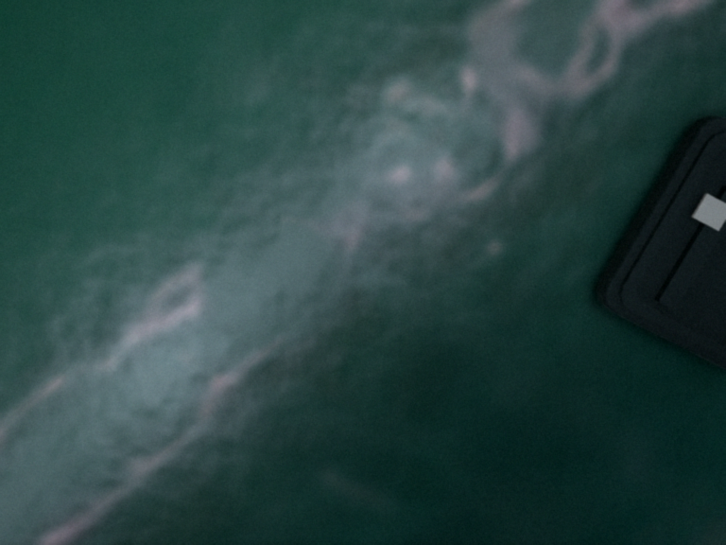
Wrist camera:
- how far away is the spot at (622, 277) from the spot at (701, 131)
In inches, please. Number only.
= 1
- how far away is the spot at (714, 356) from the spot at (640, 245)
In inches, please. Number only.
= 1
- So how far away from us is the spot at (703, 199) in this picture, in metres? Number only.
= 0.13
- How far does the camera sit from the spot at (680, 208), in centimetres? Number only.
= 13
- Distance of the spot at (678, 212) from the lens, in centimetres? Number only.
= 13
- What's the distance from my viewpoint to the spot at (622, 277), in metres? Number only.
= 0.14
